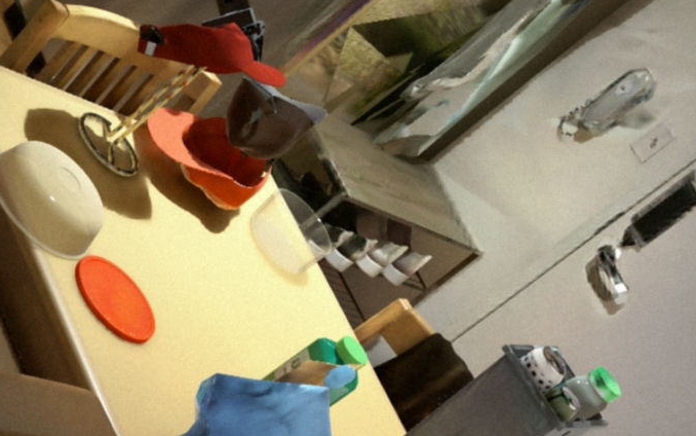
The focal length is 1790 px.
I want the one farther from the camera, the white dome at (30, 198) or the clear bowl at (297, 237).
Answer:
It's the clear bowl.
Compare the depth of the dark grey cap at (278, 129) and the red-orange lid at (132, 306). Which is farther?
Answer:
The dark grey cap lies farther out.
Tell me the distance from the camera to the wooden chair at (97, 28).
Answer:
The wooden chair at (97, 28) sits about 10.1 feet away.
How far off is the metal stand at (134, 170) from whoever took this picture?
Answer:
About 9.9 feet.
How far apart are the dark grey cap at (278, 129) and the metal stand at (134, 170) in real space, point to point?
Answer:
They're about 0.9 feet apart.
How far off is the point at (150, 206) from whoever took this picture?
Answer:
Somewhere near 9.9 feet.
